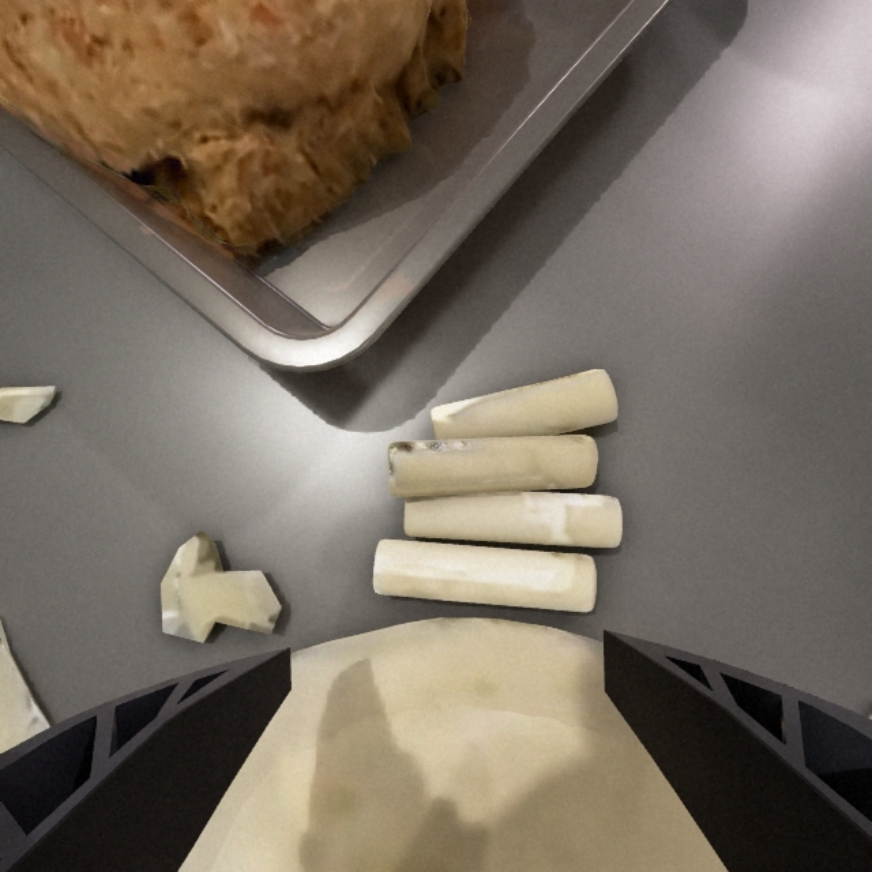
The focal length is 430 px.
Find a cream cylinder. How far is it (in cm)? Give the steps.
Pixel: (413, 458)
Endpoints: (388, 469), (598, 460)
Apparent size = √((598 − 388)² + (469 − 460)²) = 210 px
True size ≈ 7.8 cm
Distance = focal length × true size / apparent size = 430 × 7.8 / 210 = 16.0 cm
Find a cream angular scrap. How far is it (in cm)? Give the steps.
Pixel: (210, 589)
Endpoints: (166, 573), (273, 626)
Apparent size = √((273 − 166)² + (626 − 573)²) = 119 px
True size ≈ 4.8 cm
Distance = focal length × true size / apparent size = 430 × 4.8 / 119 = 17.3 cm
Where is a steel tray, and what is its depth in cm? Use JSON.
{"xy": [503, 126], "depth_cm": 20.4}
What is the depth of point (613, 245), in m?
0.194
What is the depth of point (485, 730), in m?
0.134
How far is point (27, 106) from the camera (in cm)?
15.0
